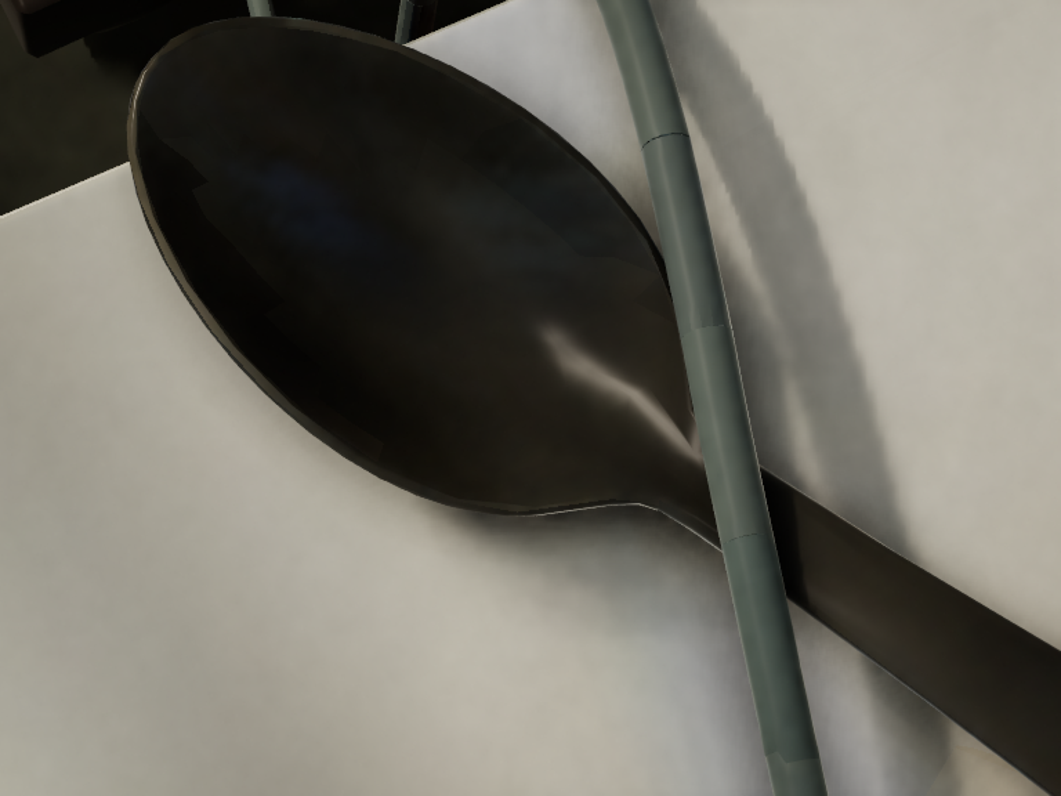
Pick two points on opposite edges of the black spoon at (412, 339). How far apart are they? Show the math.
Actual size ≈ 6.4 cm
Edges: (337, 453), (553, 130)
Apparent size = sqrt((553 - 337)^2 + (453 - 130)^2) = 389 px
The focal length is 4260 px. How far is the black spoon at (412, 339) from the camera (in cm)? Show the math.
Depth = focal length * actual size / apparent size = 4260 * 6.4 / 389 = 70.1 cm
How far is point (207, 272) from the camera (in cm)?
69.0
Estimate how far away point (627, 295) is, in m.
0.70
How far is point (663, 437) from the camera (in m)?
0.70
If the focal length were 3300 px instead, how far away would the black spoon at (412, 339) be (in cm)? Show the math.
Depth = focal length * actual size / apparent size = 3300 * 6.4 / 389 = 54.3 cm
